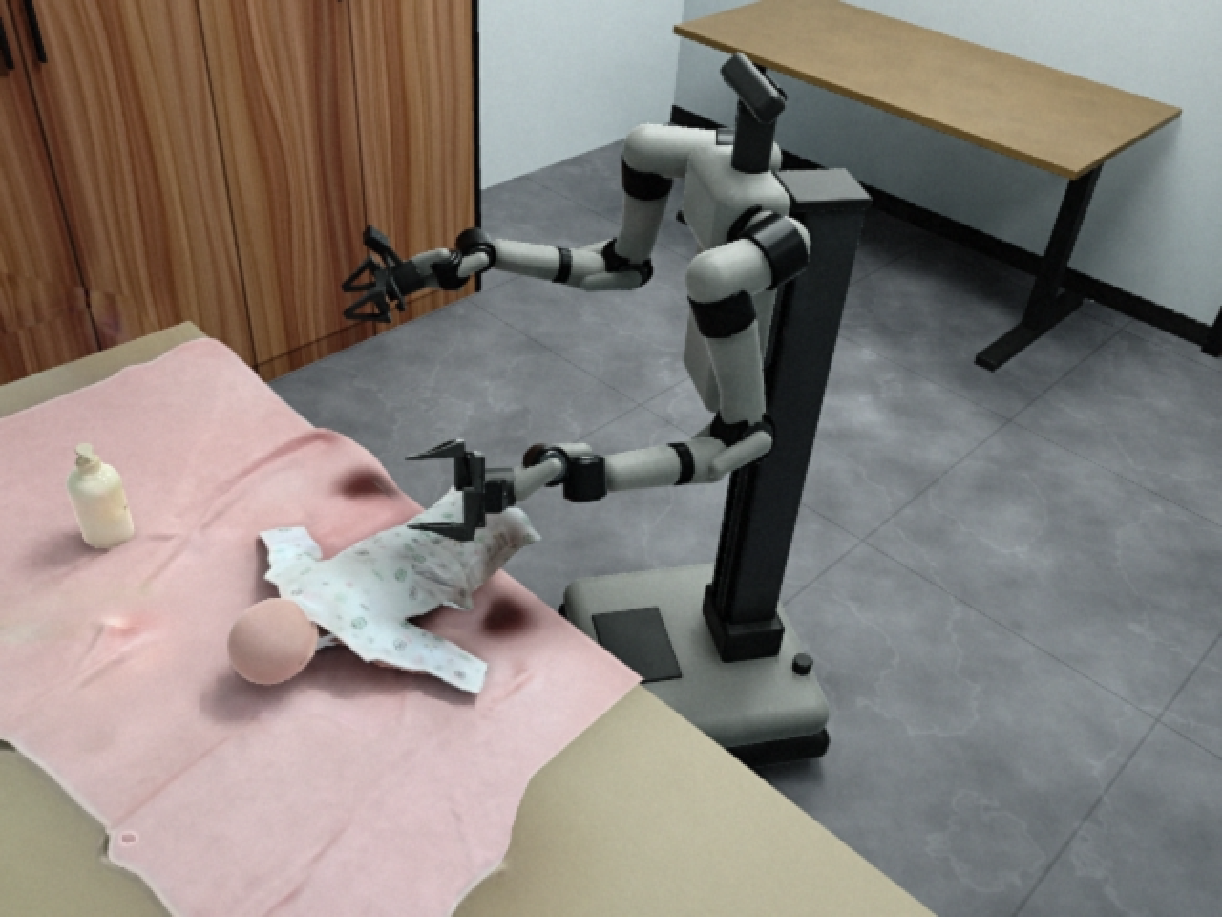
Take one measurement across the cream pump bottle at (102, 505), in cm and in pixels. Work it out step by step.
Physical size ≈ 7.4 cm
Endpoints: (74, 513), (125, 499)
Apparent size = √((125 − 74)² + (513 − 499)²) = 53 px
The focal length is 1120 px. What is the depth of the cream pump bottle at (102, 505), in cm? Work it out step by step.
Distance = focal length × physical size / apparent size = 1120 × 7.4 / 53 = 156.4 cm
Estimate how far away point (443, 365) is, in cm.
344.6
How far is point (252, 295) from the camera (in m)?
3.134
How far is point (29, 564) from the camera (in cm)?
166.6
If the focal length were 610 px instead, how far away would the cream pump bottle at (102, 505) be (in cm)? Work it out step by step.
Distance = focal length × physical size / apparent size = 610 × 7.4 / 53 = 85.2 cm
